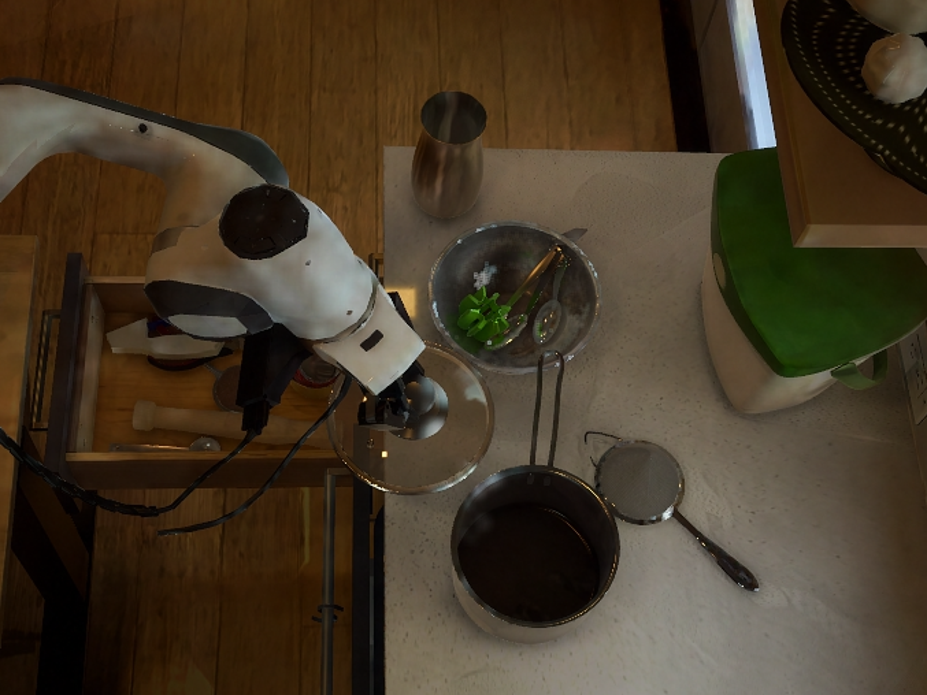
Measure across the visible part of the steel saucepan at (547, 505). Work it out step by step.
Physical size ≈ 15.0 cm
Edges: (491, 475), (620, 544)
Size in the image = √((620 − 491)² + (544 − 475)²) = 146 px
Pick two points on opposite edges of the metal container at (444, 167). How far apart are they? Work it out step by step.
Physical size ≈ 8.0 cm
Edges: (414, 151), (483, 156)
Size in the image = √((483 − 414)² + (156 − 151)²) = 69 px
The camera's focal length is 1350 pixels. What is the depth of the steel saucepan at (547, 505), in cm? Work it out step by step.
Distance = focal length × physical size ÷ size in the image = 1350 × 15.0 ÷ 146 = 138.7 cm
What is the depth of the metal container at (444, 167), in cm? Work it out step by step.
Distance = focal length × physical size ÷ size in the image = 1350 × 8.0 ÷ 69 = 156.5 cm
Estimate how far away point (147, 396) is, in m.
1.840
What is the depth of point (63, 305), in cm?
176.6
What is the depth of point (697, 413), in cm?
157.8
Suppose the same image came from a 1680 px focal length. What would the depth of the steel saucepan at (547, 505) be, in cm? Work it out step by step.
Distance = focal length × physical size ÷ size in the image = 1680 × 15.0 ÷ 146 = 172.6 cm
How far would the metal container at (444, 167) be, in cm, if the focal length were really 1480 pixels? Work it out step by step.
Distance = focal length × physical size ÷ size in the image = 1480 × 8.0 ÷ 69 = 171.6 cm
